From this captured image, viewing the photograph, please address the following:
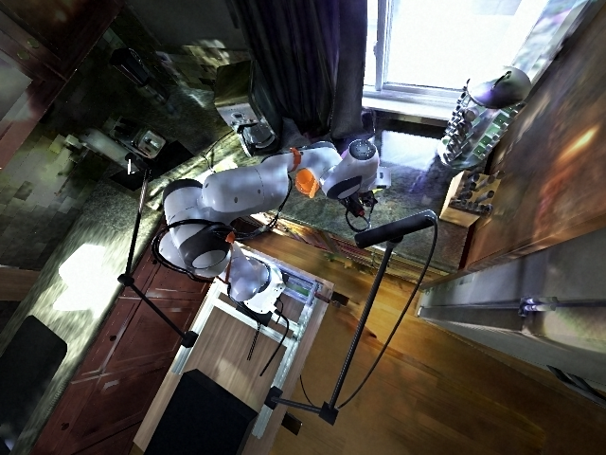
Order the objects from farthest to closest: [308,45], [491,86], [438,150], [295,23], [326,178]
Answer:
1. [438,150]
2. [308,45]
3. [295,23]
4. [491,86]
5. [326,178]

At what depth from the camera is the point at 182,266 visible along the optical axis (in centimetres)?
58.6

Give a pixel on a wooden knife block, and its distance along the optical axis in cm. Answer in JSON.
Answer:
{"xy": [454, 211], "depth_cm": 86.9}

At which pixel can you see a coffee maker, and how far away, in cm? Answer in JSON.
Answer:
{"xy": [246, 106], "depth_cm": 99.2}

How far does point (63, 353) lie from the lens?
1475mm

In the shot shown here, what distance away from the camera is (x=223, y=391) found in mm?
1039

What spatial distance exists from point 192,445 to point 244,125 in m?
1.348

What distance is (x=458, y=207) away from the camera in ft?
2.791

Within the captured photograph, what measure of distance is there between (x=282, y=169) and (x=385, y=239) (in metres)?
0.283

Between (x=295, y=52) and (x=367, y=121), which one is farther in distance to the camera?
(x=367, y=121)

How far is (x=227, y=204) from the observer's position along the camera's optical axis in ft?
1.589

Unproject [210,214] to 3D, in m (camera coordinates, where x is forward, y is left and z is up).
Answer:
(0.495, 0.190, 0.026)

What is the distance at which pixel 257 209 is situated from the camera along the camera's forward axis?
1.729 feet

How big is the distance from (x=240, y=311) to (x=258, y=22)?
119.1 centimetres

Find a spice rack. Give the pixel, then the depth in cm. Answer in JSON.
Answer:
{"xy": [484, 92], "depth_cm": 73.1}

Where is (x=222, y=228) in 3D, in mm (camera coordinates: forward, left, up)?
(495, 164, -3)

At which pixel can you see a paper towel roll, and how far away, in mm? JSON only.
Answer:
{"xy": [100, 141], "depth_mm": 1281}

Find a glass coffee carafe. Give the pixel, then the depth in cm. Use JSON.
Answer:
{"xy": [255, 134], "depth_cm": 116.9}

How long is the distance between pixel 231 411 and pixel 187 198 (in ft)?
2.951

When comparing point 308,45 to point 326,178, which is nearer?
point 326,178

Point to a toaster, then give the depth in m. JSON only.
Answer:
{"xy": [150, 141], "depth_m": 1.393}

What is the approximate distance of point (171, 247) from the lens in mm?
557

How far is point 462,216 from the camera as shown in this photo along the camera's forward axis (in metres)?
0.875
